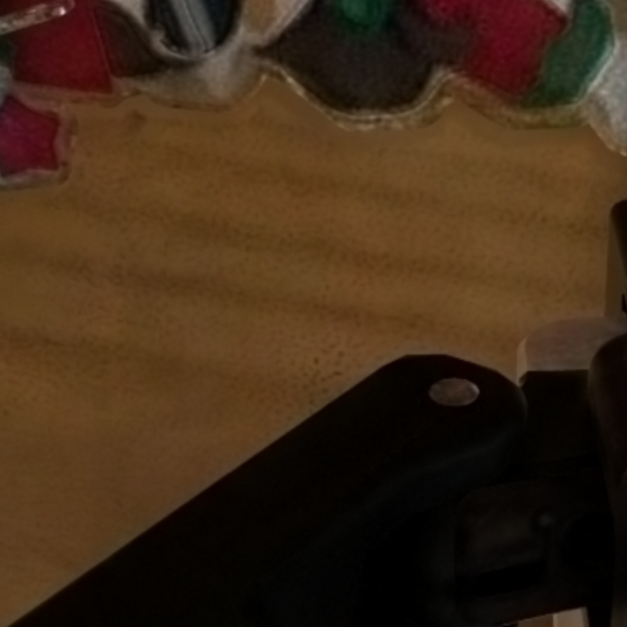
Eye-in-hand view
Out of the spot at pixel (406, 386) and the spot at pixel (99, 155), closest to the camera is the spot at pixel (406, 386).
The distance from the spot at pixel (396, 36) to the spot at pixel (278, 176) is 1.1 inches.
Between the spot at pixel (388, 204) and the spot at pixel (202, 81), the distance is 1.3 inches.
Looking through the camera, the spot at pixel (202, 81) is about 7.9 inches away.
